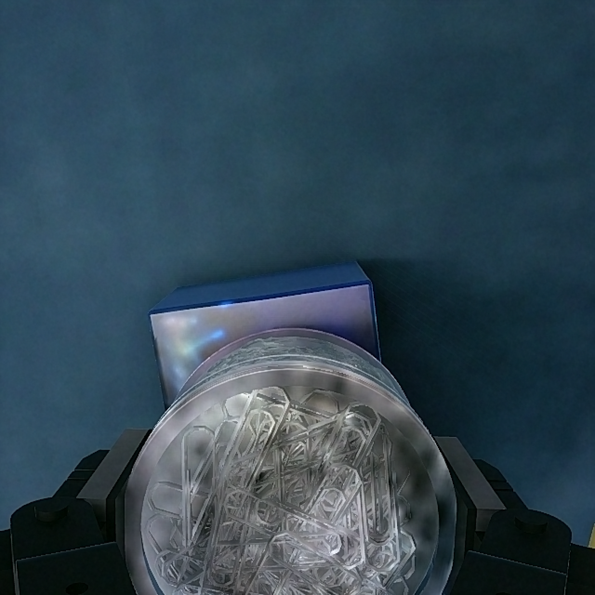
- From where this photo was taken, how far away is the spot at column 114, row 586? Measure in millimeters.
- ~78 millimeters
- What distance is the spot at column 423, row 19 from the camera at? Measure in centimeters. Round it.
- ~18 centimeters
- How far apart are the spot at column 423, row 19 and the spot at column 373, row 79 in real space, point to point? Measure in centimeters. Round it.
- ~2 centimeters
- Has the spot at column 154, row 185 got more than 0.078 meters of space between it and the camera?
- Yes
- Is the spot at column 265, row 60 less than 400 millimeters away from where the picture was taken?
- Yes
